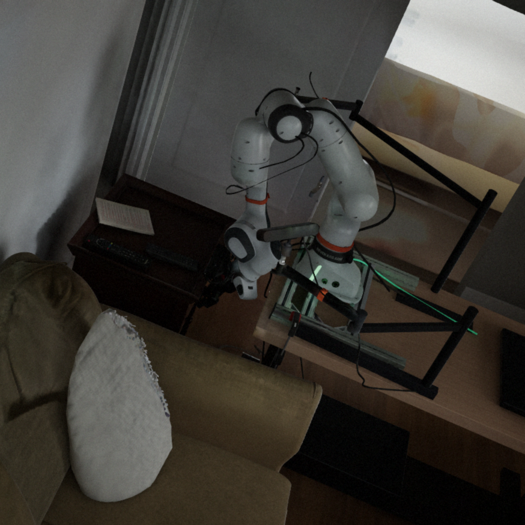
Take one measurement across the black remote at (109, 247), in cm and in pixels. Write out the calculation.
Actual span ~ 21.2 cm
Opposite edges: (86, 238), (150, 265)
Span in pixels = sqrt((150 - 86)**2 + (265 - 238)**2) = 69 px
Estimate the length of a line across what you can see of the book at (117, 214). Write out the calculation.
Actual span ~ 18.9 cm
Opposite edges: (97, 210), (151, 223)
Span in pixels = sqrt((151 - 97)**2 + (223 - 210)**2) = 56 px
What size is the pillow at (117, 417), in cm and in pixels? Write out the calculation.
Actual span ~ 48.5 cm
Opposite edges: (108, 308), (125, 499)
Span in pixels = sqrt((125 - 108)**2 + (499 - 308)**2) = 192 px
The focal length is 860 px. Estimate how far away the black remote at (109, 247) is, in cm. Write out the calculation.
Distance from the camera = focal length * actual span / span in pixels = 860 * 21.2 / 69 = 264.2 cm
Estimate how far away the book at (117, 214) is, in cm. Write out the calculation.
Distance from the camera = focal length * actual span / span in pixels = 860 * 18.9 / 56 = 290.2 cm
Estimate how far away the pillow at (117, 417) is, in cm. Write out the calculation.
Distance from the camera = focal length * actual span / span in pixels = 860 * 48.5 / 192 = 217.2 cm
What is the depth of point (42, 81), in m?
2.07
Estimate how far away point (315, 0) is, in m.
3.55
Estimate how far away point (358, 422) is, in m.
3.11
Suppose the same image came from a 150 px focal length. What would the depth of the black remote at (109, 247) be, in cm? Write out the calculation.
Distance from the camera = focal length * actual span / span in pixels = 150 * 21.2 / 69 = 46.1 cm
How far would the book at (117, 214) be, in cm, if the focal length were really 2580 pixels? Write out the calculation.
Distance from the camera = focal length * actual span / span in pixels = 2580 * 18.9 / 56 = 870.7 cm
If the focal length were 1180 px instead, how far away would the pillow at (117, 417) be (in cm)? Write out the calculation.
Distance from the camera = focal length * actual span / span in pixels = 1180 * 48.5 / 192 = 298.1 cm
